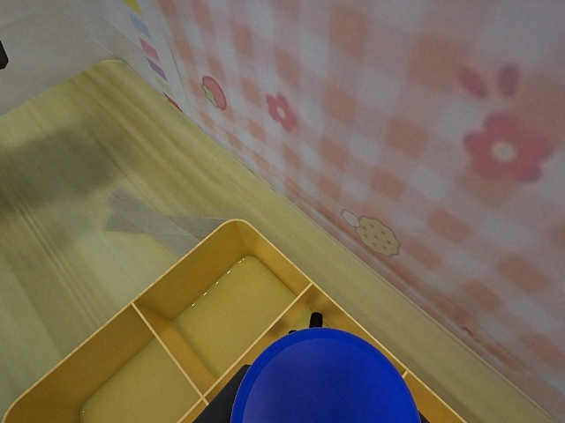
Input: The clear plastic ruler at (202, 226) is less than 0.48 meters from camera, true? Return a boolean.
Output: True
Input: Can you tell how far the spot at (43, 99) is from the camera? Roughly is fine.
Output: 0.48 meters.
Input: Which sits further from the lens, the spot at (237, 263) or the spot at (78, 199)?
Output: The spot at (78, 199).
